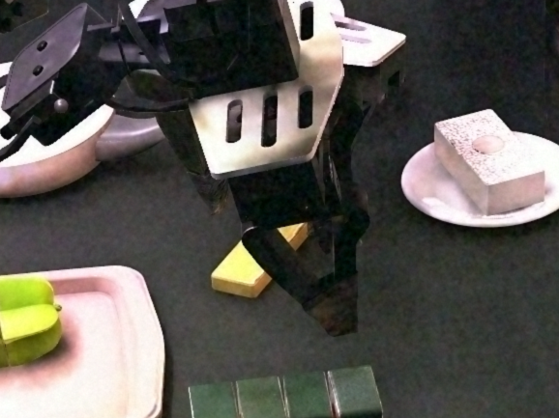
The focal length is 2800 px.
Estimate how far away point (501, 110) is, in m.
1.645
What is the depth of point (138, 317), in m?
1.463
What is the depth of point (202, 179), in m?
1.499
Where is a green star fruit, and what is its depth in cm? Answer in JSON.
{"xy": [38, 334], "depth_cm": 144.0}
